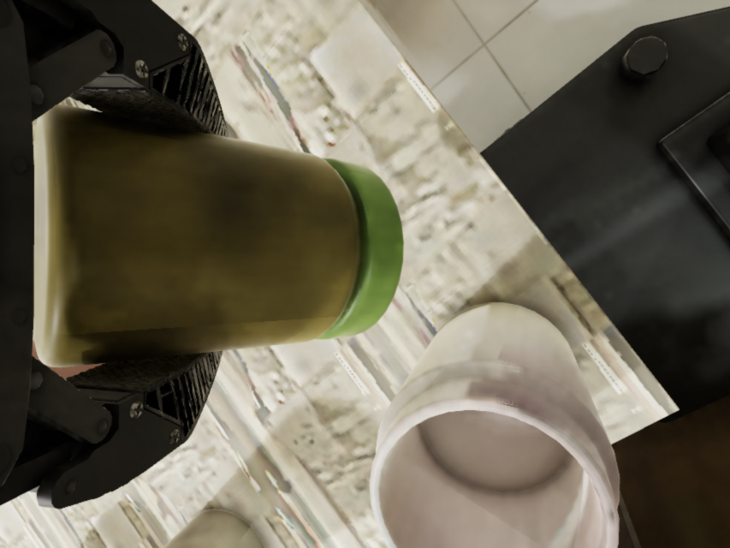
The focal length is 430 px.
From the camera's viewpoint, the closer of the spot at pixel (208, 341) and the spot at pixel (251, 1) is the spot at pixel (208, 341).
The spot at pixel (251, 1) and the jar at (230, 215) sit about 26 centimeters from each other.
Looking through the camera, the jar at (230, 215) is about 13 centimeters away.
The nearer to the camera, of the spot at pixel (688, 168) and the spot at pixel (185, 68), is the spot at pixel (185, 68).
Looking through the camera, the spot at pixel (241, 175) is about 14 centimeters away.
